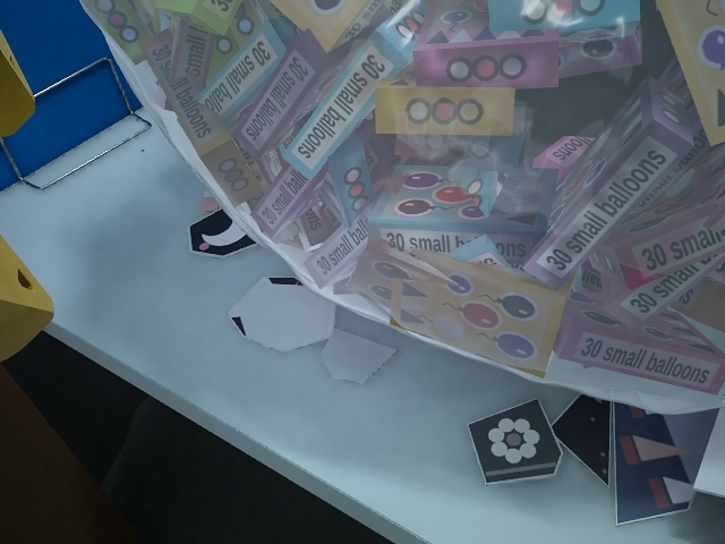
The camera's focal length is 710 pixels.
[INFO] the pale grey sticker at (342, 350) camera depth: 51.2cm
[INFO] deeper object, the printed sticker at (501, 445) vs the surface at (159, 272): the surface at (159, 272)
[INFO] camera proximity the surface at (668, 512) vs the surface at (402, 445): the surface at (668, 512)
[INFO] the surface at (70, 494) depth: 68.9cm
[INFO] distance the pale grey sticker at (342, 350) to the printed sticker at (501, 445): 13.5cm
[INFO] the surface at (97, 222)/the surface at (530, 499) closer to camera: the surface at (530, 499)
